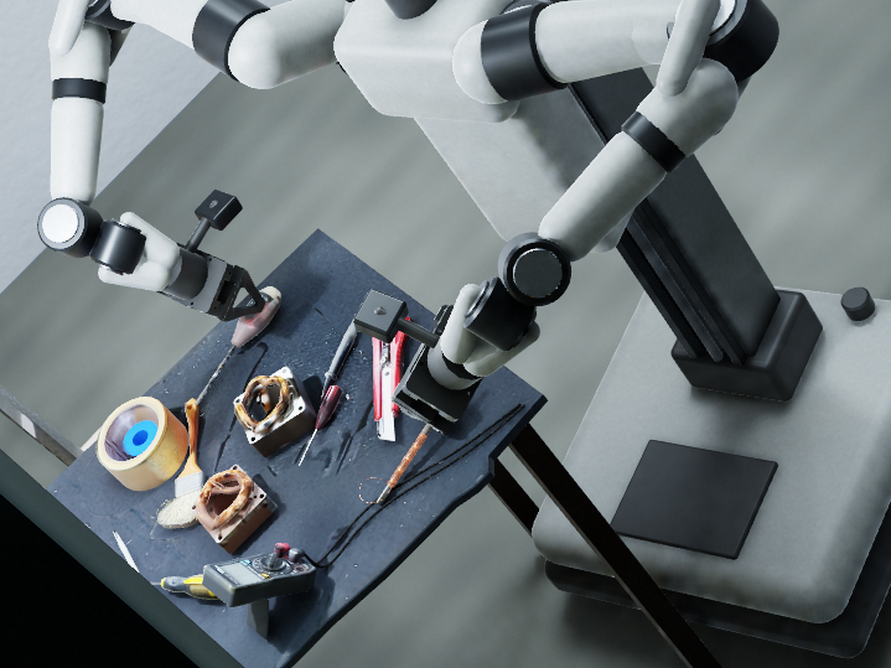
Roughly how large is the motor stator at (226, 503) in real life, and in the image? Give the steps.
Actual size ≈ 8.2 cm
Opposite edges: (205, 482), (253, 530)
Size in pixels = √((253 - 205)² + (530 - 482)²) = 68 px
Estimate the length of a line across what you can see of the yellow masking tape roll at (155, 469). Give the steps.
Actual size ≈ 10.4 cm
Opposite edges: (111, 474), (172, 414)
Size in pixels = √((172 - 111)² + (474 - 414)²) = 86 px
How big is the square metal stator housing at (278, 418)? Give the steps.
Actual size ≈ 8.9 cm
Opposite edges: (257, 376), (290, 442)
Size in pixels = √((290 - 257)² + (442 - 376)²) = 74 px
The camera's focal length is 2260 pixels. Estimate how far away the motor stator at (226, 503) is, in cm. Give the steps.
Distance = focal length × actual size / size in pixels = 2260 × 8.2 / 68 = 272.5 cm
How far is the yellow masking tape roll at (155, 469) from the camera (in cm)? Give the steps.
Distance = focal length × actual size / size in pixels = 2260 × 10.4 / 86 = 273.3 cm
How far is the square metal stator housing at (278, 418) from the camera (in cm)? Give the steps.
Distance = focal length × actual size / size in pixels = 2260 × 8.9 / 74 = 271.8 cm
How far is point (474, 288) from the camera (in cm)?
214.5
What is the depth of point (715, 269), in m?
2.88
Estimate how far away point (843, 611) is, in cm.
291.5
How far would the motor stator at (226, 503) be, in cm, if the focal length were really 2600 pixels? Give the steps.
Distance = focal length × actual size / size in pixels = 2600 × 8.2 / 68 = 313.5 cm
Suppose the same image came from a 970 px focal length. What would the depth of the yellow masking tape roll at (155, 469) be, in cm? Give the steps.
Distance = focal length × actual size / size in pixels = 970 × 10.4 / 86 = 117.3 cm
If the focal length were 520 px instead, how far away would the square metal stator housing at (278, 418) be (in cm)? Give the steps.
Distance = focal length × actual size / size in pixels = 520 × 8.9 / 74 = 62.5 cm
